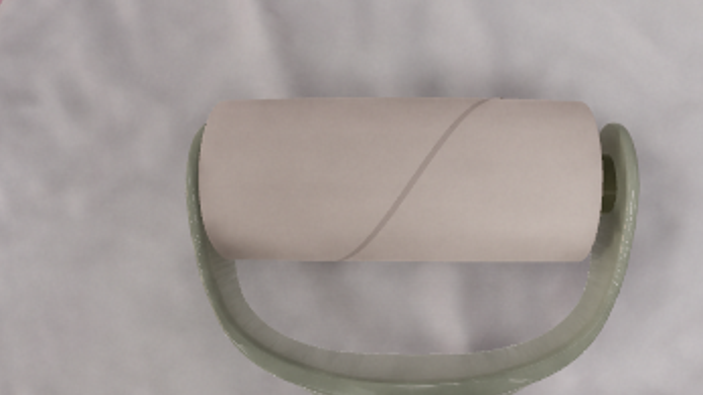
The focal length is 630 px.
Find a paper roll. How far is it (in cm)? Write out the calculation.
Position in the image: (387, 195)
Edge pixels: (199, 179), (601, 179)
Size in the image = 601 - 199 = 402 px
Real size ≈ 9.8 cm
Distance from the camera = focal length · real size / size in the image = 630 · 9.8 / 402 = 15.4 cm
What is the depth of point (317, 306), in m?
0.199
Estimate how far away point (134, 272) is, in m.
0.199
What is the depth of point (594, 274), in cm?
16.7
